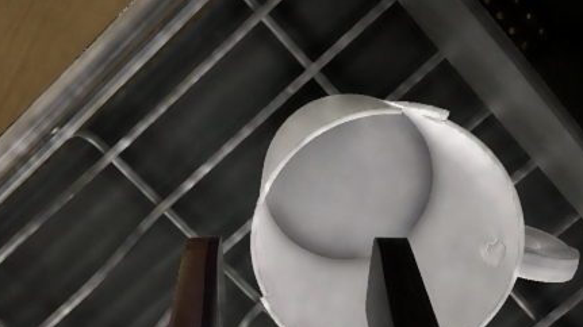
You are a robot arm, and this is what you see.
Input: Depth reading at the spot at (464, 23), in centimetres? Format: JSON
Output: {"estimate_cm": 14}
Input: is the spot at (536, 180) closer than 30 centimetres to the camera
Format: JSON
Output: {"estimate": true}
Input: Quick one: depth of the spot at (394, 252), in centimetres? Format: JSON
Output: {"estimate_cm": 11}
